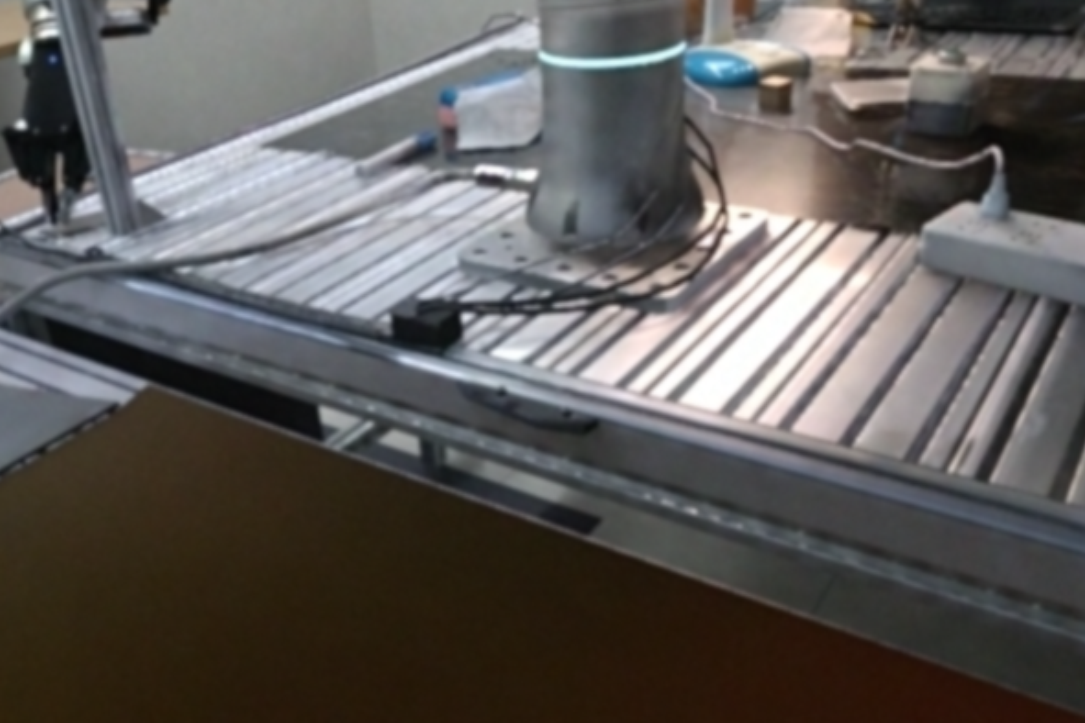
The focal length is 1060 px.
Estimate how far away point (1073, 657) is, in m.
1.47
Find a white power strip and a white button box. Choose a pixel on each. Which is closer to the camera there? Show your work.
White power strip: pixel (1025, 254), depth: about 82.4 cm
White button box: pixel (964, 90), depth: about 116.2 cm
Compare the depths: 82.4 < 116.2
Closer to the camera: white power strip
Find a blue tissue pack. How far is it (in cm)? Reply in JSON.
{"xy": [496, 112], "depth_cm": 133.7}
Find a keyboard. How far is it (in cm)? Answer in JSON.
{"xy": [957, 15], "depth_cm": 164.4}
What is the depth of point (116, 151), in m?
1.13
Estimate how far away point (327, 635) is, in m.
0.71
